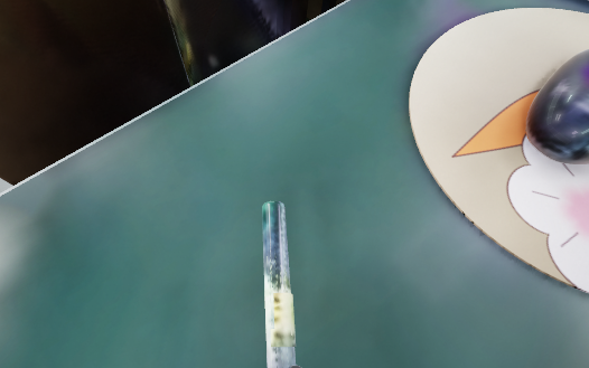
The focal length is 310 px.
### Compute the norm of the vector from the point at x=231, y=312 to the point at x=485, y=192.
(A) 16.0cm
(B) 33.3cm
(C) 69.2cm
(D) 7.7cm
A

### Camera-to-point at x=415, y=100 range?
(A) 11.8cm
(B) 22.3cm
B

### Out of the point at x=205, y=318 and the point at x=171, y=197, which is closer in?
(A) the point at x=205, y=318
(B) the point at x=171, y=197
A

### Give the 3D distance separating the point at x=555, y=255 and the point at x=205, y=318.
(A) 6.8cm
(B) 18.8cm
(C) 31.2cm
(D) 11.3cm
B

